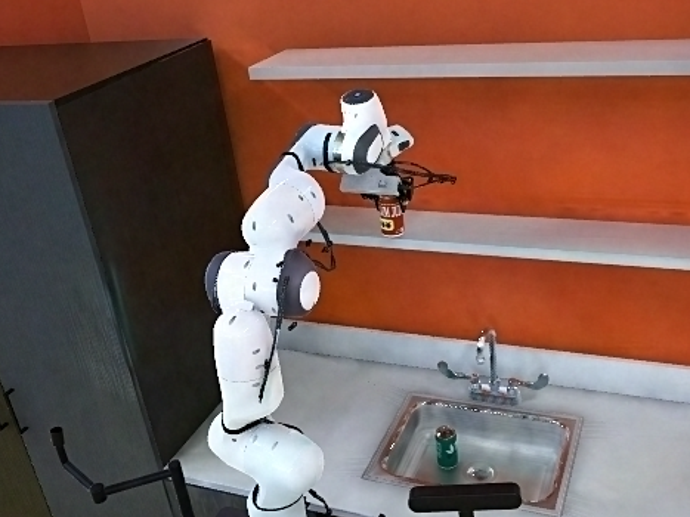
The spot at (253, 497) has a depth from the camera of 1.50 meters.
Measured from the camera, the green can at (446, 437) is 2.03 meters away.
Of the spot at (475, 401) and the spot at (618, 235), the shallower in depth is the spot at (618, 235).
